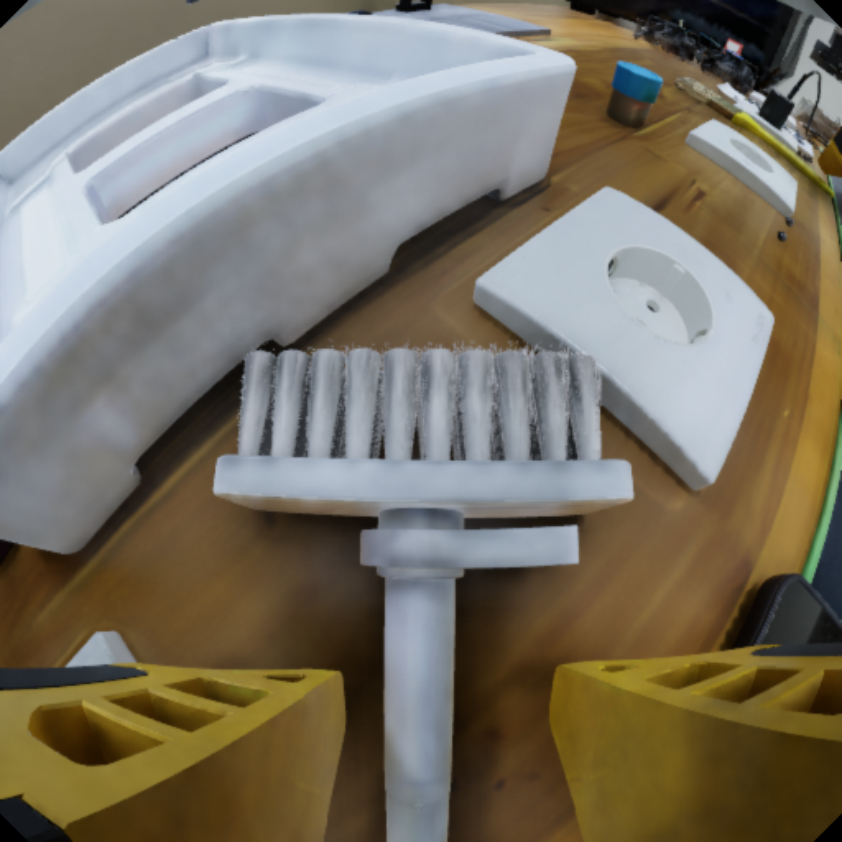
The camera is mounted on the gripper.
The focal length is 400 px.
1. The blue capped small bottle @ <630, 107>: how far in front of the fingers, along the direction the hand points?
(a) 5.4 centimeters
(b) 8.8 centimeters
b
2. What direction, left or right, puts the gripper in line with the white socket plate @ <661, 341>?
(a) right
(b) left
a
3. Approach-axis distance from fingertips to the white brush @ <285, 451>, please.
0.7 centimeters
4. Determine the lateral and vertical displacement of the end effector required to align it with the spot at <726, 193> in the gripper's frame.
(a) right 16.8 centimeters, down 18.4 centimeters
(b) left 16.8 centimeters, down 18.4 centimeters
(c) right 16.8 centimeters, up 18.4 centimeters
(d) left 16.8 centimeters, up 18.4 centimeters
c
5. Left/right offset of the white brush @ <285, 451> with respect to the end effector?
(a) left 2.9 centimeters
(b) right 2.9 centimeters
a
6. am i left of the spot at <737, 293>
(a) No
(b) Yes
b
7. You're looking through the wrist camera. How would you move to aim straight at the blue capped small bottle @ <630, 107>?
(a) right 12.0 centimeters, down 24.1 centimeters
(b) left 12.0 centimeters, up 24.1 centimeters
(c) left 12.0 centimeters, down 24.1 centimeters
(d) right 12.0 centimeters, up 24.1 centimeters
d
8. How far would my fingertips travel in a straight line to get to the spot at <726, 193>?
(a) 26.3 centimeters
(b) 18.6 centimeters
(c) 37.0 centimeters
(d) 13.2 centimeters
a
